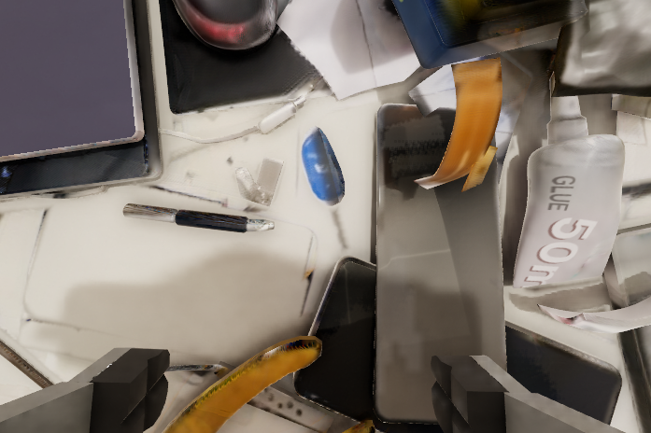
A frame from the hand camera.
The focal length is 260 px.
> The glue tube at (583, 216), relative to the gripper: left side or right side? Format: JSON
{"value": "right"}
> To point the jaws dead-on at the white paper scrap at (377, 42), how much should they move horizontally and vertically in the gripper's frame in cm? Format: JSON Use signs: + is right and down.
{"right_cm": 4.0, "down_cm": -13.8}
> In the approach direction, what's the distance between the fingertips and the spot at (559, 114) in cm? Format: JSON
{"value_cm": 4.0}
> How far would my fingertips travel in a straight line to get to the spot at (92, 83) in cm? Format: JSON
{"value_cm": 15.2}
> depth of the white paper scrap at (377, 42)
In cm, please. Format: JSON
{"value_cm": 13.9}
> What's the vertical misalignment between the gripper heading and the glue tube at (583, 216), seen in the wrist cam in cm? Format: JSON Count down as positive.
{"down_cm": -4.5}
